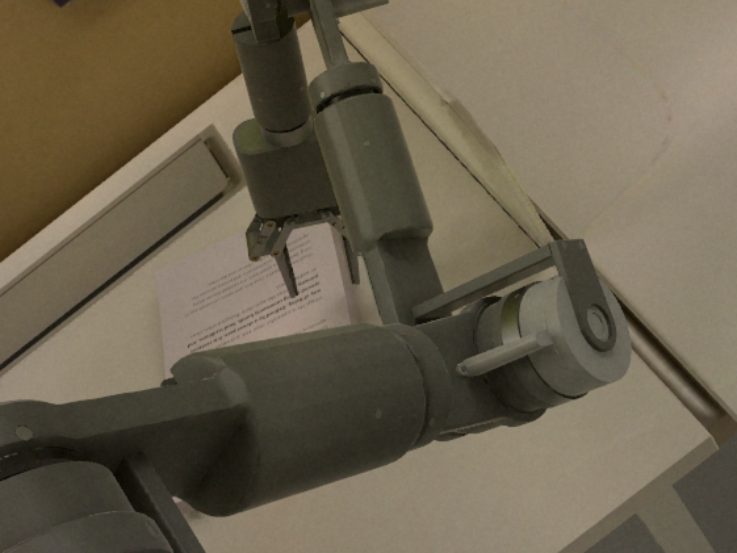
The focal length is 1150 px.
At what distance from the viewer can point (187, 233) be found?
1332mm

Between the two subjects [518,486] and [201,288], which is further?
[201,288]

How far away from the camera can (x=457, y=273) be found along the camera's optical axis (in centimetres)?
110.8

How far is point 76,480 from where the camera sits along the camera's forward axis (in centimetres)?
44.2

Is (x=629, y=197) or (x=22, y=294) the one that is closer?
(x=629, y=197)

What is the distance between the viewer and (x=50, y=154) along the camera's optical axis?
1.444 m

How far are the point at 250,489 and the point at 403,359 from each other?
4.79 inches

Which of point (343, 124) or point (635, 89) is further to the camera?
point (635, 89)

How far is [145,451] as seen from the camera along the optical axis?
509 millimetres

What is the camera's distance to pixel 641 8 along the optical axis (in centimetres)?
119.1

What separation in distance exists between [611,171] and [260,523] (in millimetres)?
464

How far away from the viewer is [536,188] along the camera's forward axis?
1121 mm

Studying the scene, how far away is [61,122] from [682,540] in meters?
0.873

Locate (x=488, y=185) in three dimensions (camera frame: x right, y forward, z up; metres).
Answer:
(0.119, 1.145, 0.090)

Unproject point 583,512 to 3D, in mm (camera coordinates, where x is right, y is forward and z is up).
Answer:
(171, 908, -188)

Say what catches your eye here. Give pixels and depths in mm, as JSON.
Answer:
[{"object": "grey cable port cover", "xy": [234, 179], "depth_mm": 1345}]

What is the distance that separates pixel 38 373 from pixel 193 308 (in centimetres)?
22.6

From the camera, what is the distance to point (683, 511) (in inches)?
41.95
